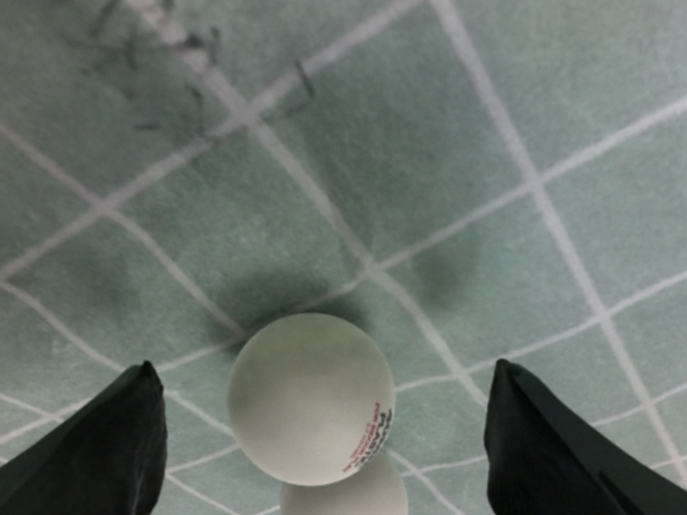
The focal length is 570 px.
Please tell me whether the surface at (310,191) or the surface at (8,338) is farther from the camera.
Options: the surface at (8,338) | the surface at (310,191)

the surface at (8,338)

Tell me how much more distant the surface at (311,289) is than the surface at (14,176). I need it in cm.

2.1 cm.

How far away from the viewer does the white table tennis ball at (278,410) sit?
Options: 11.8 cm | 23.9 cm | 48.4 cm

11.8 cm

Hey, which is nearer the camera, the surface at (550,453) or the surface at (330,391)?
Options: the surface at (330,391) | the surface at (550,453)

the surface at (550,453)

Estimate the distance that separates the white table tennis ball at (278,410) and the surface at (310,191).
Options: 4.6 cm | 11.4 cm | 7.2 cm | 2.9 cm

4.6 cm

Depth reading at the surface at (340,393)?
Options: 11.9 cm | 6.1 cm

11.9 cm

